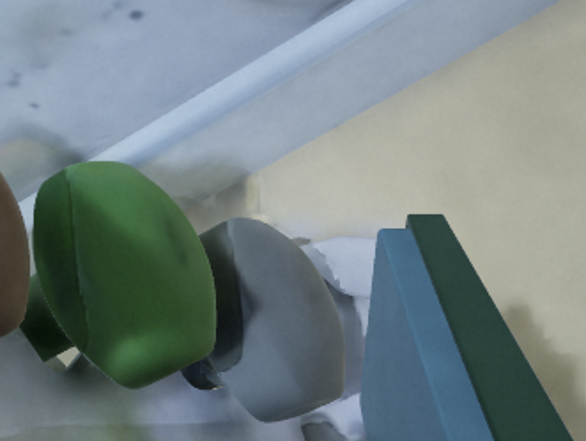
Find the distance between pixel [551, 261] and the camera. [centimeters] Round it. 40 cm.
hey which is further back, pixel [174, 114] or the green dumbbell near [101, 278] Pixel [174, 114].
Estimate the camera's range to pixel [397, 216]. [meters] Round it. 0.44 m.
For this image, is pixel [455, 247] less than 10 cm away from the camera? Yes.
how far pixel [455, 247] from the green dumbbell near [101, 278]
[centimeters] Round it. 19 cm.
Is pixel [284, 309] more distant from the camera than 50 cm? No.
